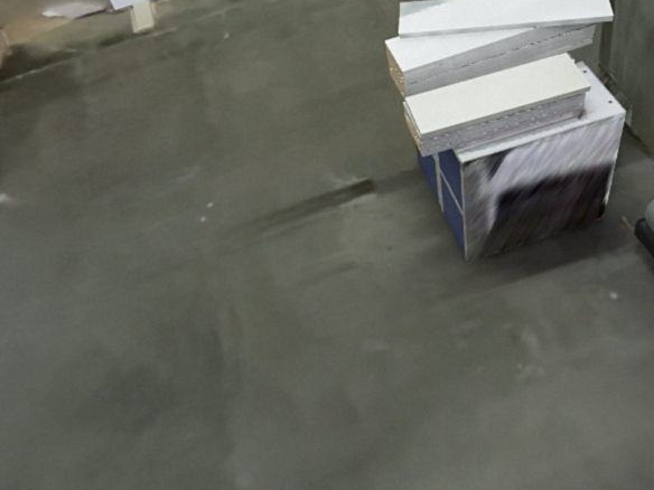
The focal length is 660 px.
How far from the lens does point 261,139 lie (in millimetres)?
2248

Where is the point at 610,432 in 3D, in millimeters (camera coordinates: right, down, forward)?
(633, 415, 1481)

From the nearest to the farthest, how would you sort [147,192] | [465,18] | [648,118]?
[465,18] → [648,118] → [147,192]

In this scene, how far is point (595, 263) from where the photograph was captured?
172.8 cm

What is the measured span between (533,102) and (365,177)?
2.336 feet

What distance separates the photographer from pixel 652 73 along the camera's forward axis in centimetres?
174.3

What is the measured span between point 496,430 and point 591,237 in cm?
60.4

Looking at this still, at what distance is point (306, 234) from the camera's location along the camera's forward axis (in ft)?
6.467

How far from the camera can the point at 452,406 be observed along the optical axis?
1586mm

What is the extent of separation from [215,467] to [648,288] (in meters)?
1.156

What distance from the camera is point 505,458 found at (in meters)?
1.496

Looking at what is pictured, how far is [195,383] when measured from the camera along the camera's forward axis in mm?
1757

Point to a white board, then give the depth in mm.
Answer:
[502,92], 1478 mm

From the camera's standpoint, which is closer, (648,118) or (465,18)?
(465,18)

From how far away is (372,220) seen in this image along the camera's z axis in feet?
6.407

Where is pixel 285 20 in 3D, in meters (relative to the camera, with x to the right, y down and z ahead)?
(-0.170, -0.915, 2.635)

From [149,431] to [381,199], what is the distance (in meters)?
0.897

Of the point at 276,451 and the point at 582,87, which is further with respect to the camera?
the point at 276,451
